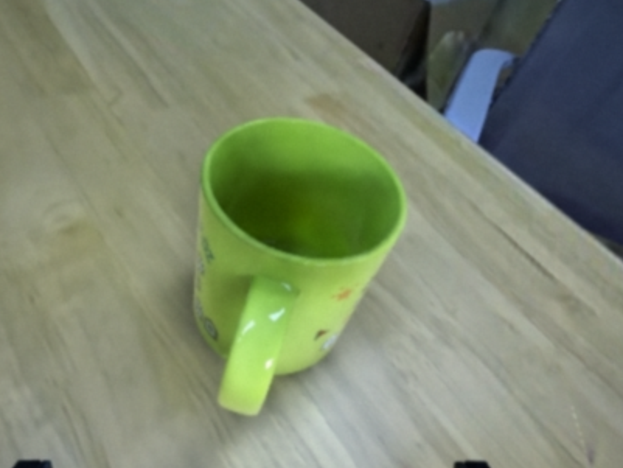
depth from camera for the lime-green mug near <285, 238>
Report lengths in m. Around 0.271 m
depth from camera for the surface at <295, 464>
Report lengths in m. Around 0.204 m
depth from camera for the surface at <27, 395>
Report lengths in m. Around 0.195 m
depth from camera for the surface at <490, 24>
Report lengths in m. Around 1.294 m
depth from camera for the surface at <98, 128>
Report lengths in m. Around 0.316 m
